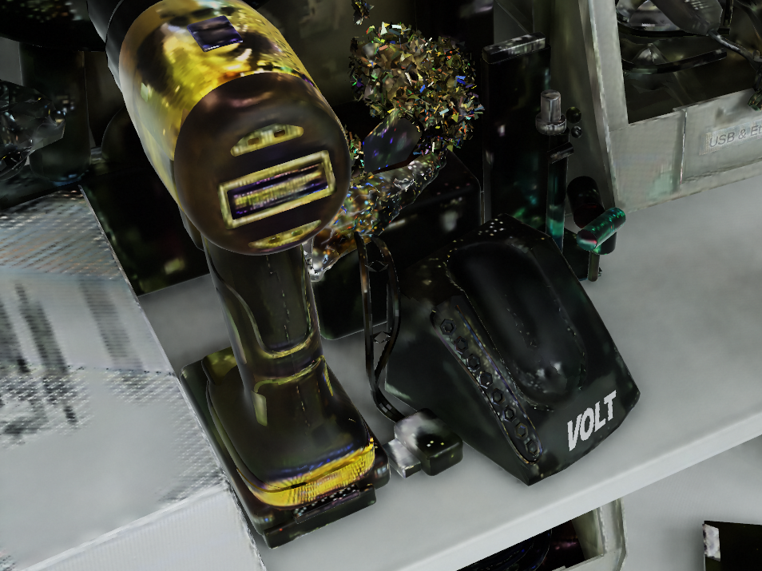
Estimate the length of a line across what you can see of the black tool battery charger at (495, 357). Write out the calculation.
True size ≈ 11.9 cm
Endpoints: (432, 253), (563, 470)
Apparent size = sqrt((563 - 432)^2 + (470 - 253)^2) = 253 px
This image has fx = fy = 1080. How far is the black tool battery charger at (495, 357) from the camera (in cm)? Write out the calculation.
Distance from the camera = focal length * true size / apparent size = 1080 * 11.9 / 253 = 50.8 cm
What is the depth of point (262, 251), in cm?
35.9
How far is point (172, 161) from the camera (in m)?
0.34
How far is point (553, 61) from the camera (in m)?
0.62
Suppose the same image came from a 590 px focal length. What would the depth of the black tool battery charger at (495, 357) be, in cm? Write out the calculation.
Distance from the camera = focal length * true size / apparent size = 590 * 11.9 / 253 = 27.8 cm
